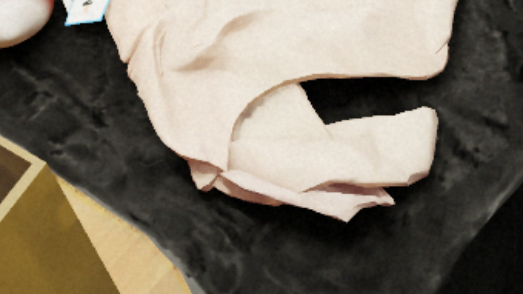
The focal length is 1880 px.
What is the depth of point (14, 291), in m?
1.05
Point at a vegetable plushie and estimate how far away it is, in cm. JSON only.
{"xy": [19, 3], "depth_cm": 140.2}
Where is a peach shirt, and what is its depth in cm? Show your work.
Pixel: (251, 100)
Edge pixels: (107, 23), (430, 76)
Apparent span = sqrt((430 - 107)^2 + (76 - 23)^2) = 327 px
Physical span ≈ 25.0 cm
Distance from the camera = focal length * physical span / apparent span = 1880 * 25.0 / 327 = 143.7 cm
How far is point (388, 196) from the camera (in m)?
1.29
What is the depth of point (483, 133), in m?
1.33
